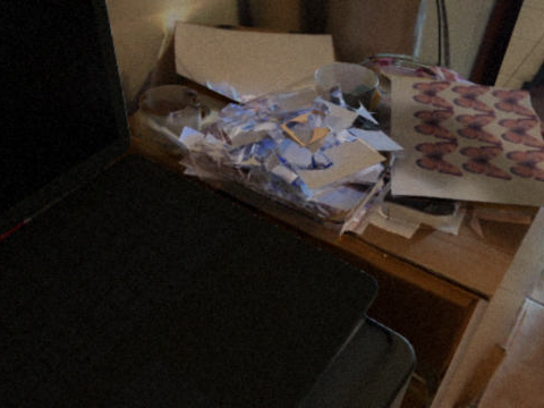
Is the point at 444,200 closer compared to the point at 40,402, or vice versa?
the point at 40,402

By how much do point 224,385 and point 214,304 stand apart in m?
0.061

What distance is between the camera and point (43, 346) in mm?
347

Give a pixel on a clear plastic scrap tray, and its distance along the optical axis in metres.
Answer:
[288, 212], 0.528 metres

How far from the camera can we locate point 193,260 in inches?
16.00

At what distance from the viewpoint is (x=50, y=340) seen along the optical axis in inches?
13.80

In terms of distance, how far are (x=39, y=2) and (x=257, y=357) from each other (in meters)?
0.270

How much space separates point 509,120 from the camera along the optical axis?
62.7cm

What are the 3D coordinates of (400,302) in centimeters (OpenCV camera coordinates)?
(12.4, 9.5, 54.7)

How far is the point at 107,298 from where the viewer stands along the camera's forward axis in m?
0.377

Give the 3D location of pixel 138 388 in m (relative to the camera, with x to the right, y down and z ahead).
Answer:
(-0.079, 0.110, 0.329)

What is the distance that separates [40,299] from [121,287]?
5.5cm

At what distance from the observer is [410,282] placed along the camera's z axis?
524mm

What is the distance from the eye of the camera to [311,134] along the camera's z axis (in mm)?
544

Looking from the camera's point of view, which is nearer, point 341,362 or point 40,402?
point 40,402

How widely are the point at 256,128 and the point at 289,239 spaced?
0.598 feet

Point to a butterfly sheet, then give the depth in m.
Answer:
[462,147], 0.588 m

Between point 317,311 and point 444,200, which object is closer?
point 317,311

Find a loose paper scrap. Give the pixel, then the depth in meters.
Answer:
(236,141), 0.558 meters

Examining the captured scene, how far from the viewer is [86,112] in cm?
43.6
